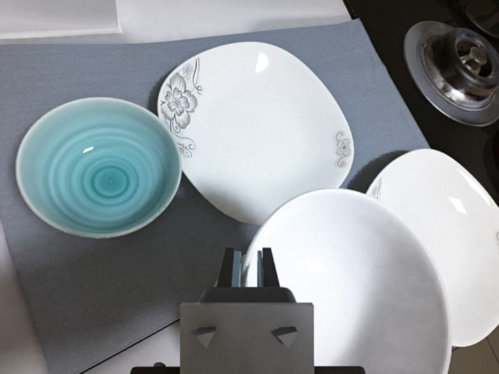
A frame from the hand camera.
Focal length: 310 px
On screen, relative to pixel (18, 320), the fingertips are higher.
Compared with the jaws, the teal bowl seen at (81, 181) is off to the left.
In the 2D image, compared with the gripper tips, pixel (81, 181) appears higher.
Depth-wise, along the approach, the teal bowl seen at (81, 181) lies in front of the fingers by 5 in.
